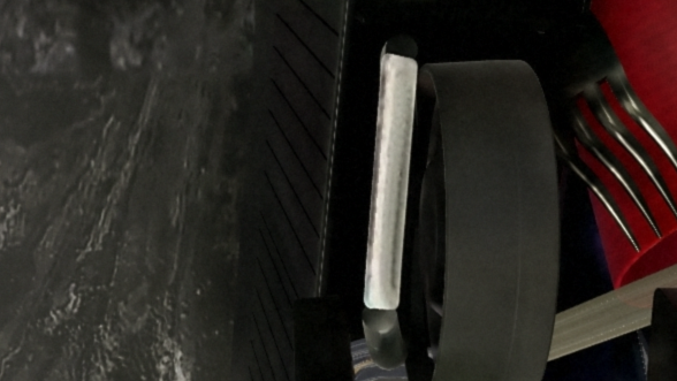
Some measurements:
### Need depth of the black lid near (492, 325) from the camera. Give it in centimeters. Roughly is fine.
22 cm.

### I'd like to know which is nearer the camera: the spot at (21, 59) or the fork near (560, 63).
The fork near (560, 63).

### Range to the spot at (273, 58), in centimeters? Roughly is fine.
33 cm.

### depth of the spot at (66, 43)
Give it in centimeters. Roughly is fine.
39 cm.

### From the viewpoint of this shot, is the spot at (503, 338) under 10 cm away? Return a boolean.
False

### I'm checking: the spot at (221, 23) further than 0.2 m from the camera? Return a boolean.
True

